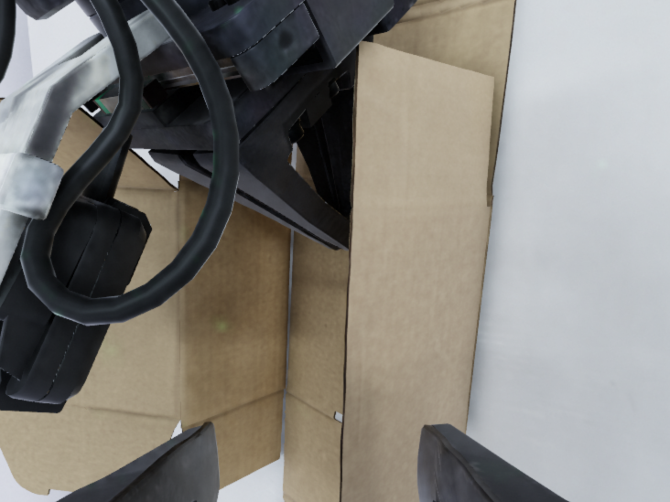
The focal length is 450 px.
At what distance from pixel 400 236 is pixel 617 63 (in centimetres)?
7.4

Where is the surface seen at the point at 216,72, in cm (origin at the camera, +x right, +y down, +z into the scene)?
(-2.1, -3.2, 8.0)

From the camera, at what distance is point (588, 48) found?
0.415 ft

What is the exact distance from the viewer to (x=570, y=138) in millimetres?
132

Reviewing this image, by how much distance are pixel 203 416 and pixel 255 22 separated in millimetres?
172

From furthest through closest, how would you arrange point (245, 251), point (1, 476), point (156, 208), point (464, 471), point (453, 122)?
1. point (1, 476)
2. point (245, 251)
3. point (156, 208)
4. point (453, 122)
5. point (464, 471)

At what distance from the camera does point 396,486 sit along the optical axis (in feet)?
0.465

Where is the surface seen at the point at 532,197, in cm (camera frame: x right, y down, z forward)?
(6.1, -1.7, 14.1)

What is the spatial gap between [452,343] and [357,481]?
0.052 m

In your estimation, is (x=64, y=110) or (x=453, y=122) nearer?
(x=64, y=110)

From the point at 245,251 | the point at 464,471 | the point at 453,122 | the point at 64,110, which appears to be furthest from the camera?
the point at 245,251

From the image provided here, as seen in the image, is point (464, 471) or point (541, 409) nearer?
point (464, 471)

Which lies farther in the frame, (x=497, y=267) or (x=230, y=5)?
(x=497, y=267)

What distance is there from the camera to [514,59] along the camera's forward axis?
0.141 m

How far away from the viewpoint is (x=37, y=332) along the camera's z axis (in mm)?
95

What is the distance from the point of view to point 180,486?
68mm

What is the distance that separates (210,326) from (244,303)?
0.019m

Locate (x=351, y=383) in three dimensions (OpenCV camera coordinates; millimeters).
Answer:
(5, 36, 122)

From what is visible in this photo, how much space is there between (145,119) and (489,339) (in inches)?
5.08

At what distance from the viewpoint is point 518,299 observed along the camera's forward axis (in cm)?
14.7

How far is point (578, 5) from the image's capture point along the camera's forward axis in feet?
0.418

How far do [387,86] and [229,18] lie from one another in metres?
0.047

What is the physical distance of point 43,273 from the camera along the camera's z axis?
0.080 metres
